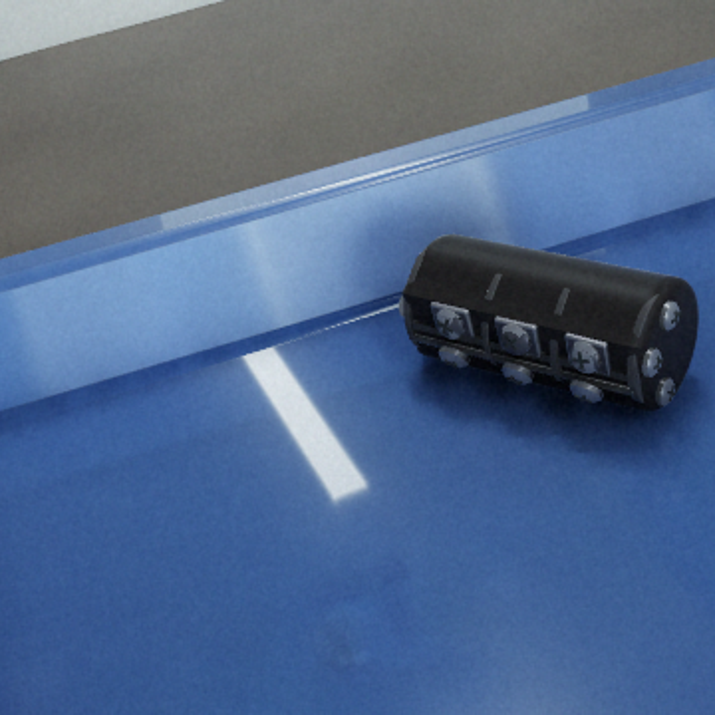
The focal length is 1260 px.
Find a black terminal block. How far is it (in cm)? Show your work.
Position in the image: (624, 356)
Opposite edges: (402, 295), (693, 351)
Span in the image = √((693 - 402)² + (351 - 295)²) = 296 px
Physical span ≈ 6.5 cm
Depth = focal length · physical span / span in the image = 1260 · 6.5 / 296 = 27.7 cm
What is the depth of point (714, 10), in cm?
47.0
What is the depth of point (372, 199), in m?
0.319
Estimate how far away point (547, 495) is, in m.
0.254
